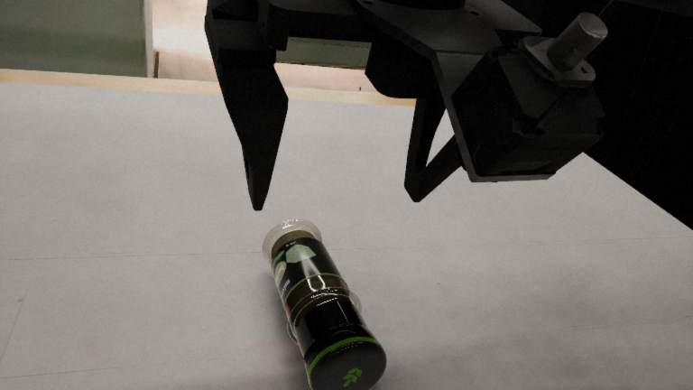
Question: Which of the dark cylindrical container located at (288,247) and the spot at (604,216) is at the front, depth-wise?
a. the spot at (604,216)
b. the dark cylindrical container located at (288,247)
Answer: b

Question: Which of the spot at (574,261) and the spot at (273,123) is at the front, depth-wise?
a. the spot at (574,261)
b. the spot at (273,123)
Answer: b

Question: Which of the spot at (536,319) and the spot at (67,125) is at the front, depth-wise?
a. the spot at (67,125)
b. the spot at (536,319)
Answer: b

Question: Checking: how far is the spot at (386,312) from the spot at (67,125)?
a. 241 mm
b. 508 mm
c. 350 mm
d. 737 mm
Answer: c

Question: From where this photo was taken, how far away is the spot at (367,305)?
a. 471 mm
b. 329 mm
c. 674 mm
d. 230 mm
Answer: b

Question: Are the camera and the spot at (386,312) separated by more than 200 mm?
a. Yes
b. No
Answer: a

